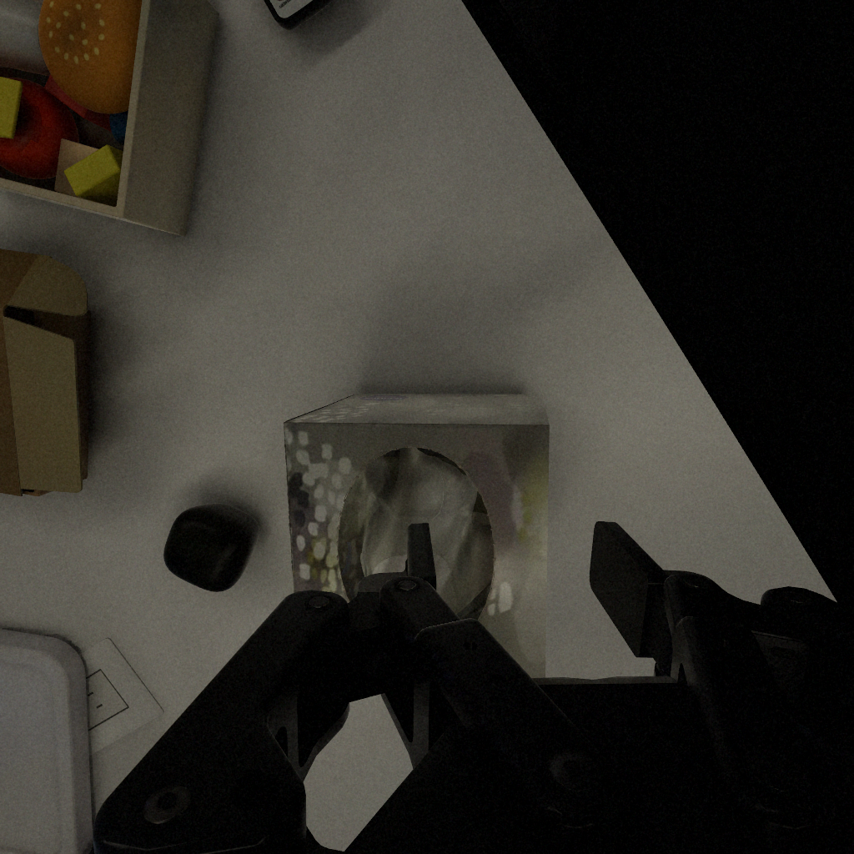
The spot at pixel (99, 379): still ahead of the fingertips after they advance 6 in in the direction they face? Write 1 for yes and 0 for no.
1
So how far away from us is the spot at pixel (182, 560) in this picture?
13.4 in.
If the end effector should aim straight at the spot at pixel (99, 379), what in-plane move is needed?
Left by 9.6 in and up by 1.0 in.
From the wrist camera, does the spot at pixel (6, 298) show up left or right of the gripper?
Left.
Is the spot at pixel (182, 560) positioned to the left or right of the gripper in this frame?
Left.
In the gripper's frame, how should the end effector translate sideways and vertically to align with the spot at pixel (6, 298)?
Left by 10.3 in and up by 3.1 in.
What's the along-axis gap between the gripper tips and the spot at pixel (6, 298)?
7.0 in.
